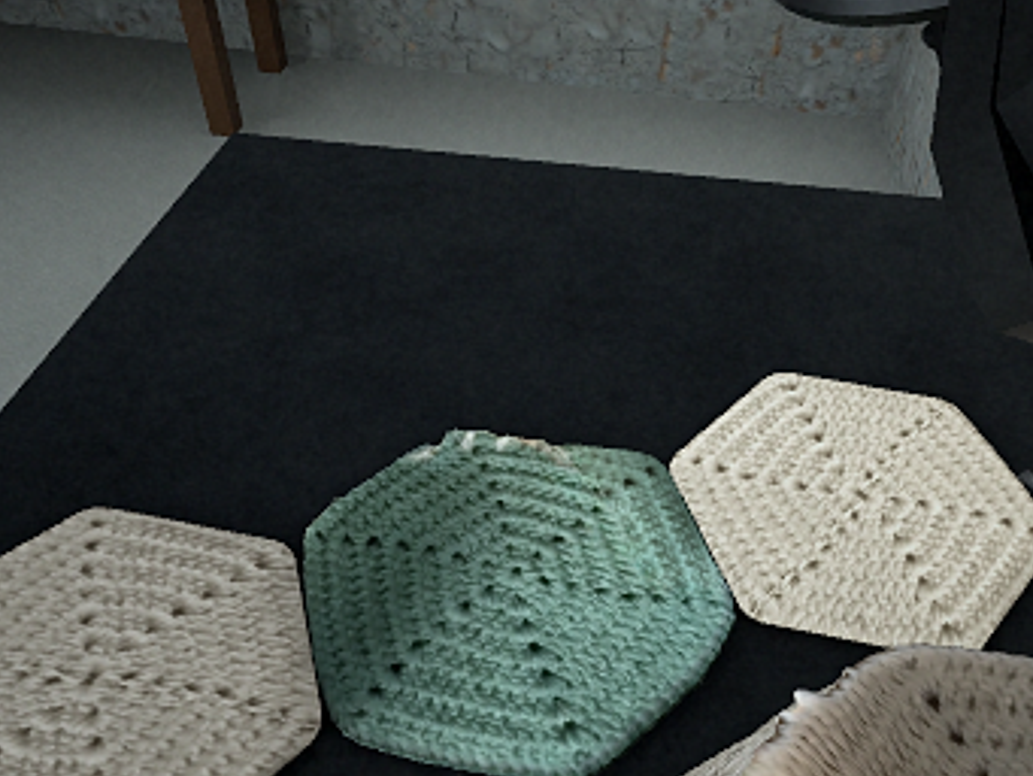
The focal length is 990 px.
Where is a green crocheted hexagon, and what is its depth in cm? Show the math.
Position in the image: (513, 592)
Edge pixels: (303, 578), (729, 636)
Size in pixels = √((729 − 303)² + (636 − 578)²) = 430 px
Actual size ≈ 16.9 cm
Depth = focal length × actual size / size in pixels = 990 × 16.9 / 430 = 38.9 cm
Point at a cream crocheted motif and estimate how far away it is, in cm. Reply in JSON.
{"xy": [870, 531], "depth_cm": 42.4}
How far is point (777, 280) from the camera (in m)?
0.550
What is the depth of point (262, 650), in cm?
36.9
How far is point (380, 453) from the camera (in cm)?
44.6
